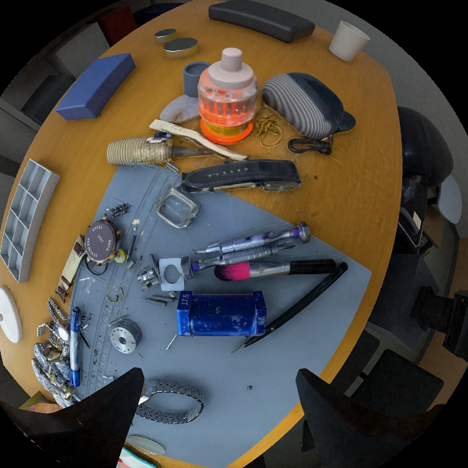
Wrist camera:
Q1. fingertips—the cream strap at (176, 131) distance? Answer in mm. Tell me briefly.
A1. Roughly 218 mm.

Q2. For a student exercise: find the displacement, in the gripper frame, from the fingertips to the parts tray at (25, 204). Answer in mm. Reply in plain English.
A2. 287 mm to the left, 124 mm up and 94 mm forward, gripper frame.

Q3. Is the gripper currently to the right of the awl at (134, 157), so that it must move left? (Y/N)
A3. Y

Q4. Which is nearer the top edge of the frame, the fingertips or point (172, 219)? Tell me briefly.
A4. Point (172, 219) is nearer the top of the frame than the fingertips.

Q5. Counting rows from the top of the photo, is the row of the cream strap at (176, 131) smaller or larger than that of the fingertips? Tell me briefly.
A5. The row number is smaller for the cream strap at (176, 131).

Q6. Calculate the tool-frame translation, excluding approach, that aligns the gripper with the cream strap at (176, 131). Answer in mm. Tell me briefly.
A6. Move 47 mm to the left and 181 mm up.

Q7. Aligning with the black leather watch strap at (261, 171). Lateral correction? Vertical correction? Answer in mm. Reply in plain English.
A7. 38 mm to the right and 131 mm up, then it's aligned.

